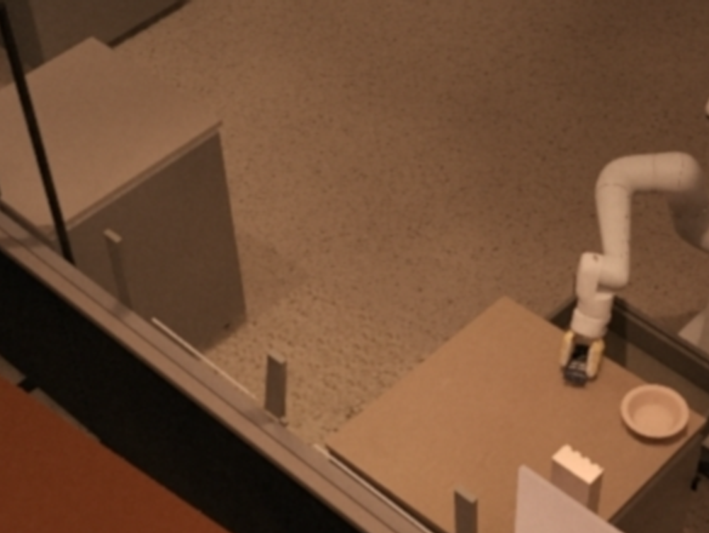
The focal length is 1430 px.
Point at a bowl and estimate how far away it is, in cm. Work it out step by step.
Position in the image: (655, 412)
Opposite edges: (622, 410), (688, 410)
Span in pixels = 688 - 622 = 66 px
Actual span ~ 15.6 cm
Distance = focal length * actual span / span in pixels = 1430 * 15.6 / 66 = 338.0 cm
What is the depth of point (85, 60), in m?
4.562
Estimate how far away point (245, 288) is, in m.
5.072
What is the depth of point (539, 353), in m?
3.627
